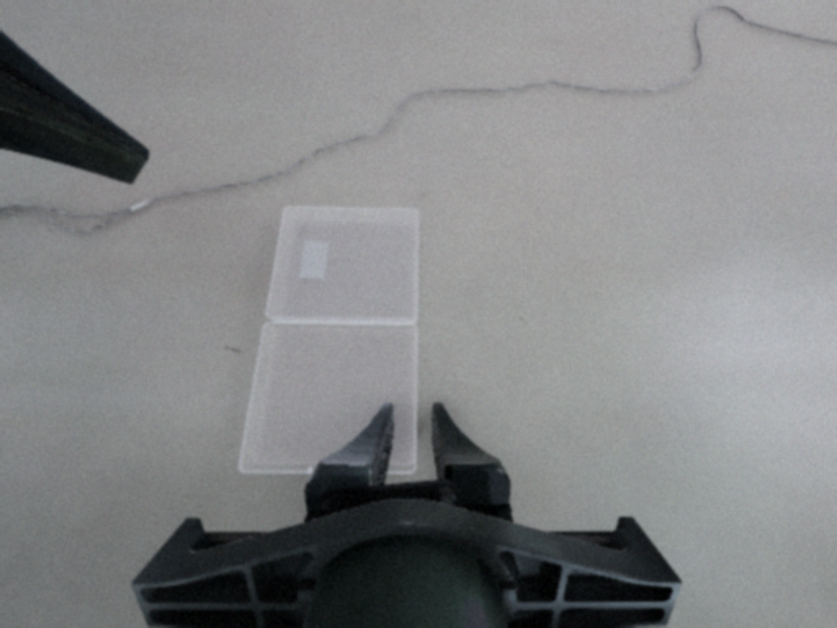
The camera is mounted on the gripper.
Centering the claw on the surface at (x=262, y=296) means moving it 4.6in left and 2.8in up.
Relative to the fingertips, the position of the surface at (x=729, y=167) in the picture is higher.
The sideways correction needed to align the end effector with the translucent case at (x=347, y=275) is 2.1in left.
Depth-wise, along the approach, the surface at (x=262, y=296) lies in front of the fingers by 2.0in.
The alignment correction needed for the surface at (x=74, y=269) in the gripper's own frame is 10.6in left and 3.6in up.
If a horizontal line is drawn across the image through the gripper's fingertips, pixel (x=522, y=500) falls below it.
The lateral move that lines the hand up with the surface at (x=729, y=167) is 11.6in right.
